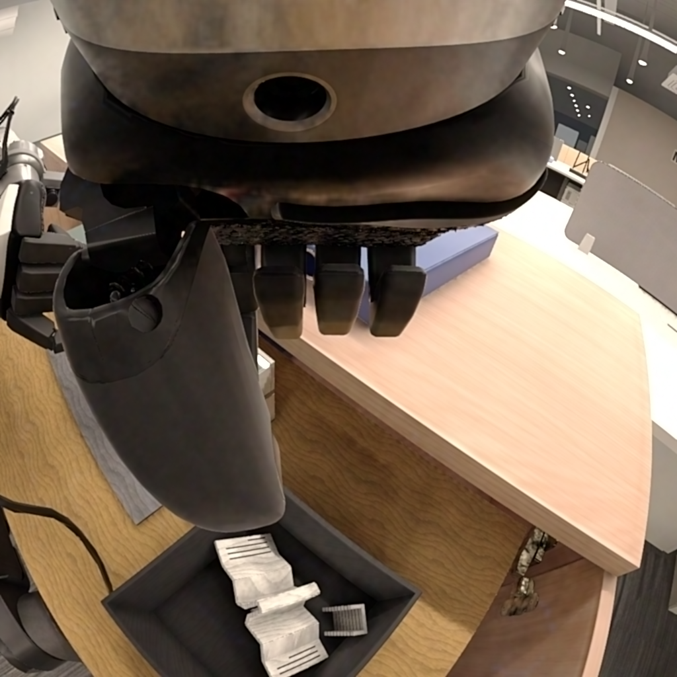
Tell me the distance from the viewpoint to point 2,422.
0.243 meters.
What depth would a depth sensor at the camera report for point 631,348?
0.312 meters.
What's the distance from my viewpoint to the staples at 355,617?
0.177 meters.
